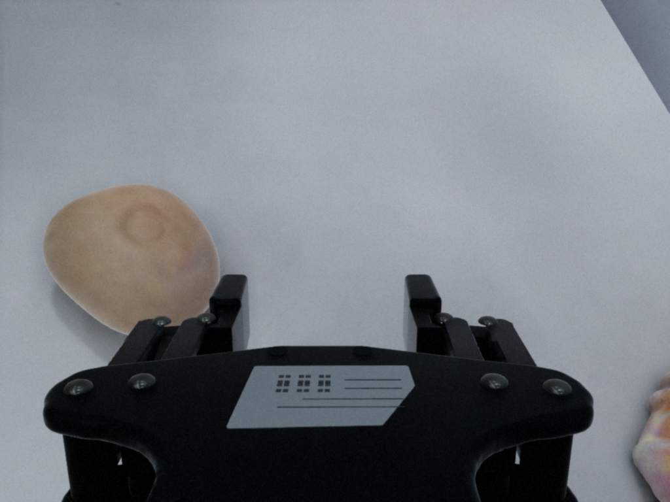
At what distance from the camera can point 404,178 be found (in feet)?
1.169

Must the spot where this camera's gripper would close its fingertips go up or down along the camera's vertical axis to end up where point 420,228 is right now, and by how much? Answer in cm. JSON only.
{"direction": "up", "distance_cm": 2.8}

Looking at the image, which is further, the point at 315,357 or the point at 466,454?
the point at 315,357

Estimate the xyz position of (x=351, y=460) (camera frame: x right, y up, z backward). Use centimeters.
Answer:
(0.2, -2.9, -8.9)

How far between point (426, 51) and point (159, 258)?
25.9cm

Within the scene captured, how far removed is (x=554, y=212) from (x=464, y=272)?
79 millimetres

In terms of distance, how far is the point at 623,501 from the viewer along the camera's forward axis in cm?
28.4

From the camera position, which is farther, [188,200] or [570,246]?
[570,246]

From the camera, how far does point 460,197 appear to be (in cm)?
35.9

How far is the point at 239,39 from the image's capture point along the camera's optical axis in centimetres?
38.4

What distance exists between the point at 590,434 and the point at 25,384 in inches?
9.67

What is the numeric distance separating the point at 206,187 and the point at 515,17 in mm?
280

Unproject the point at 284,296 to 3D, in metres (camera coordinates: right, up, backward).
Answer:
(-0.023, -0.021, -0.298)

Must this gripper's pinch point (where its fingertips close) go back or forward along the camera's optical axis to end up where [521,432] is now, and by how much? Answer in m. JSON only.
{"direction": "back", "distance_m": 0.077}

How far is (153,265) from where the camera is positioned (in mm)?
237

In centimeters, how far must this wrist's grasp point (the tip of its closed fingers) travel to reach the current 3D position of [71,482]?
8.2

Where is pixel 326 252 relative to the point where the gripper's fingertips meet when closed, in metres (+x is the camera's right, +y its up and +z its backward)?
(-0.002, 0.015, -0.141)

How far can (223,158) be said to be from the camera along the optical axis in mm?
333

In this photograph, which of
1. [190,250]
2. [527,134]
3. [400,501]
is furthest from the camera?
[527,134]

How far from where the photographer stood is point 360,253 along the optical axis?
1.056ft

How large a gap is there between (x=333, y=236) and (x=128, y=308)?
4.67 inches

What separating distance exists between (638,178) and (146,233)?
0.310 m

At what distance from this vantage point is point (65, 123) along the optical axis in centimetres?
32.1

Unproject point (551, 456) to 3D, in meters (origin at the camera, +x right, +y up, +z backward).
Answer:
(0.036, -0.034, -0.108)

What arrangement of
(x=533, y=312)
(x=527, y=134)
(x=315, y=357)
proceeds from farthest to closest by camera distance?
(x=527, y=134) > (x=533, y=312) > (x=315, y=357)

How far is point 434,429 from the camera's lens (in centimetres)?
9.6
